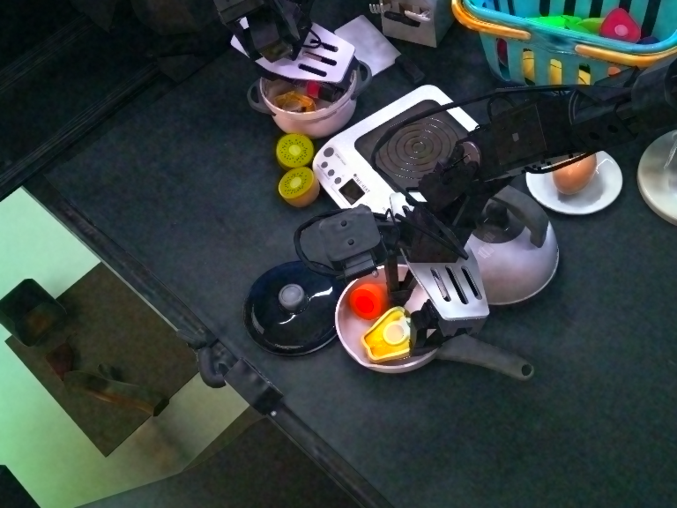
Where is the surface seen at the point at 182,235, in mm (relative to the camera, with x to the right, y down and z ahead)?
(-179, -21, 926)

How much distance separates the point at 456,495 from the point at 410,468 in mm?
47

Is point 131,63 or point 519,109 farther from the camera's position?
point 131,63

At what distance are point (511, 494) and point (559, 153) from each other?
326mm

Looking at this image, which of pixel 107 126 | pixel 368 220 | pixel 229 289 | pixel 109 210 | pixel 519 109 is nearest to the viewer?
pixel 519 109

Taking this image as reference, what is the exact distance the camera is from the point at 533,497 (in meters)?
0.706

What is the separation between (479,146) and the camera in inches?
24.16

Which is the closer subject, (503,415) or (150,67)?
(503,415)

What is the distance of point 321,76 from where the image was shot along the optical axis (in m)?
0.895

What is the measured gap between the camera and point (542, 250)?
0.784 meters

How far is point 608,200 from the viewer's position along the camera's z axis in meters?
0.852

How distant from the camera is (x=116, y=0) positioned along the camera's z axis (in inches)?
44.33

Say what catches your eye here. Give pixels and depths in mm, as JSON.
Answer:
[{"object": "halved kiwi", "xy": [301, 145], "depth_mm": 937}]

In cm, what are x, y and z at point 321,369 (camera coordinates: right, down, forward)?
(-1.7, 11.5, 80.5)

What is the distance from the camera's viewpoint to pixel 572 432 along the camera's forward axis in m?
0.732

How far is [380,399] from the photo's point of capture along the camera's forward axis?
0.778m

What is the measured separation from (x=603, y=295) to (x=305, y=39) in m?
0.419

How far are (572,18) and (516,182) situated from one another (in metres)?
0.242
